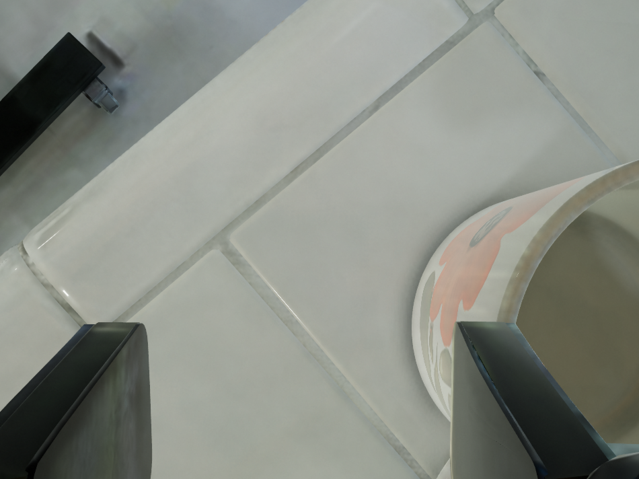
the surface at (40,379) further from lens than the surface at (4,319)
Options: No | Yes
No
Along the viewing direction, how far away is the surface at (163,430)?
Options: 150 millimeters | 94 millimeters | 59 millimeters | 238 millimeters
238 millimeters
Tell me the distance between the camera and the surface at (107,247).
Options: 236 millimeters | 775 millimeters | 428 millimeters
236 millimeters
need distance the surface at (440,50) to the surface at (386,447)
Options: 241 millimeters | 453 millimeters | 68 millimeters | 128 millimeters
128 millimeters
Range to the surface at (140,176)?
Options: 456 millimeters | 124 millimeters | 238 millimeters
238 millimeters
